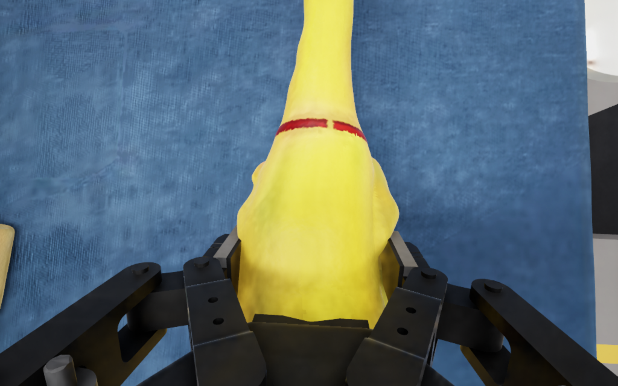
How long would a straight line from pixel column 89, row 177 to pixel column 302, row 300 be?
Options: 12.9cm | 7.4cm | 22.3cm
22.3cm

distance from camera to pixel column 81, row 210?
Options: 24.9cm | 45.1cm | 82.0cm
24.9cm

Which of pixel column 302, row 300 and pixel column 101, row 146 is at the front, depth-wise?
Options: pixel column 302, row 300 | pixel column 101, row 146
pixel column 302, row 300

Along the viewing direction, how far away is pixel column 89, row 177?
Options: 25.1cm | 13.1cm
25.1cm

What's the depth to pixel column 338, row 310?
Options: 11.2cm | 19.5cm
11.2cm

